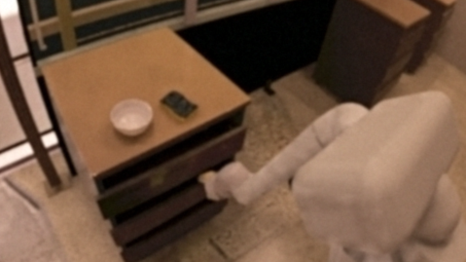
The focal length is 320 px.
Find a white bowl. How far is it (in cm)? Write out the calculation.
Location: (131, 124)
Edges: (110, 117), (151, 117)
Size in the image = 151 - 110 = 41 px
True size ≈ 12.2 cm
Distance from the camera = focal length * true size / size in the image = 320 * 12.2 / 41 = 95.2 cm
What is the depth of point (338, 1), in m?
2.194
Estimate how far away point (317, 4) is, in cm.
238.5
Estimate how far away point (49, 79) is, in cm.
104.7
